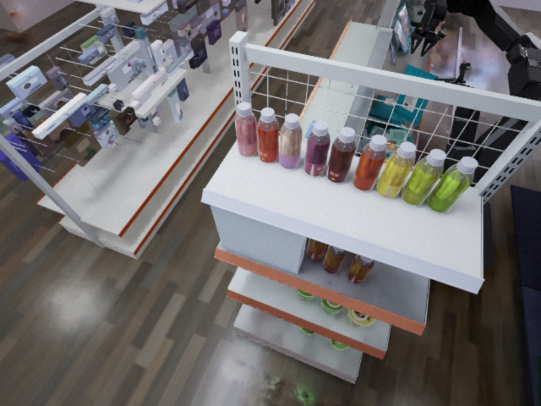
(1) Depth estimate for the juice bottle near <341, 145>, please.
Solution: Depth: 0.80 meters.
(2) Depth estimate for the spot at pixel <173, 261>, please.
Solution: Depth: 2.25 meters.
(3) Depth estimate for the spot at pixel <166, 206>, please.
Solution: Depth: 2.37 meters.
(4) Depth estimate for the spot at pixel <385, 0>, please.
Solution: Depth: 2.25 meters.
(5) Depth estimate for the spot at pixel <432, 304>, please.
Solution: Depth: 2.05 meters.
